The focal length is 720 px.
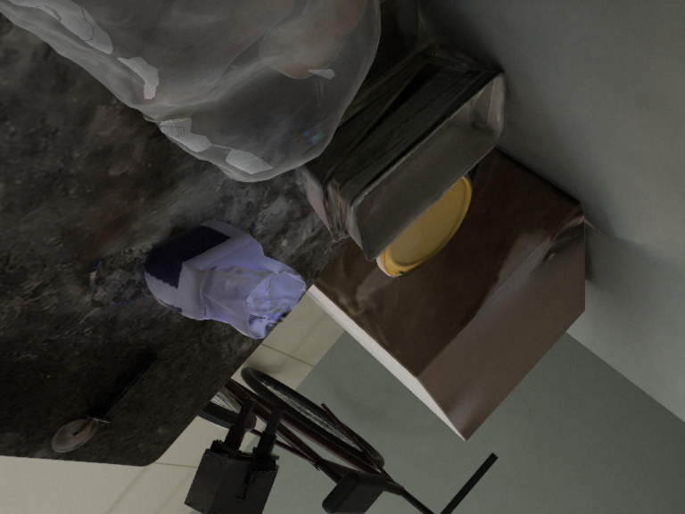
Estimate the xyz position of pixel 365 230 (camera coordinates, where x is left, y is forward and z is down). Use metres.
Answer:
(-0.032, 1.001, -0.037)

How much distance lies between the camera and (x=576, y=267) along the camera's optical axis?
1439mm

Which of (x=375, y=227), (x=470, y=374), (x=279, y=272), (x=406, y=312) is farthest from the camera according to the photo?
(x=470, y=374)

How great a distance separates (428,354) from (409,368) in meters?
0.038

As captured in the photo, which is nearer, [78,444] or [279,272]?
[279,272]

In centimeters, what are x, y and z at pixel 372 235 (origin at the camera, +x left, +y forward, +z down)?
(-4.1, 99.7, -3.0)

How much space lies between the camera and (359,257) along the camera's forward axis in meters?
1.304

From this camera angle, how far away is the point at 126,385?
3.410 feet

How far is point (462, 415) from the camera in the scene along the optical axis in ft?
4.940

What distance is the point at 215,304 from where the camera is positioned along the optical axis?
35.72 inches

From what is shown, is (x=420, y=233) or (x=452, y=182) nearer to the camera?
(x=452, y=182)

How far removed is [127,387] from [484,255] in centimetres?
61.7

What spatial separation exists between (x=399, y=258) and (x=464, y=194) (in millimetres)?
149

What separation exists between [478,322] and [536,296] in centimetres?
20.1

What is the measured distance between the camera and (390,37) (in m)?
1.003

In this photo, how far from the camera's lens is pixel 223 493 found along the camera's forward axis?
3.385 feet

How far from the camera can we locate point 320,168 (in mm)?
911
